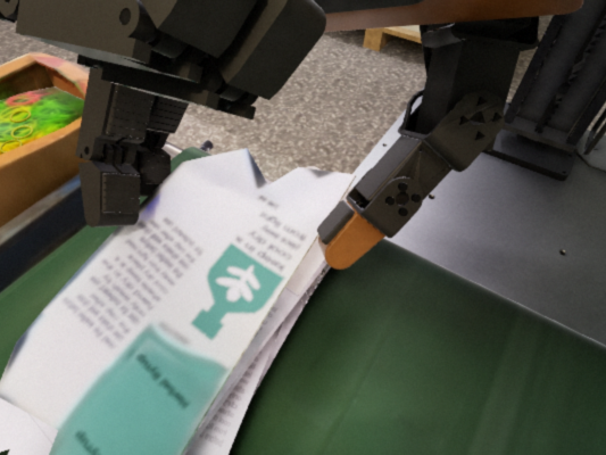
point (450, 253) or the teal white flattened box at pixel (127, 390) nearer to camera The teal white flattened box at pixel (127, 390).
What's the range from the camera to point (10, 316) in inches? 11 in.
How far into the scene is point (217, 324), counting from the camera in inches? 8 in.
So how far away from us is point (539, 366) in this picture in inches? 11 in.
